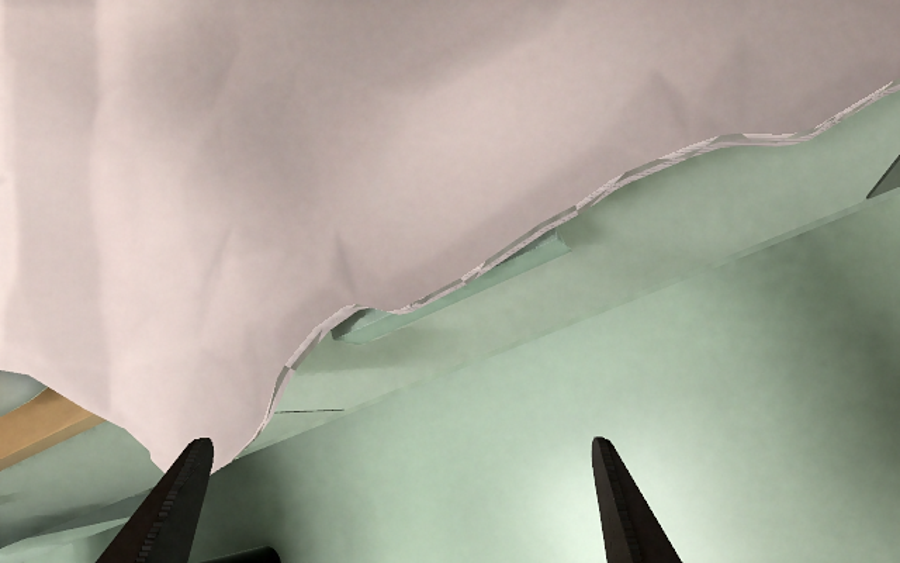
Operator: Figure out whether pixel (231,379) lies left or right of the hand.
Robot: Left
Operator: Figure out whether pixel (546,59) lies left or right of the hand.
Robot: Right
Operator: Figure out whether pixel (606,285) lies left or right of the hand.
Robot: Right
Operator: Report the distance pixel (546,59) lies ahead of the fingertips along the gripper's heading. Roughly is fine. Don't use digits.
Robot: Fifteen centimetres
Operator: How far must I push the gripper forward so the fingertips line up with pixel (231,379)? Roughly is fine. Don't use digits.
Robot: Ten centimetres
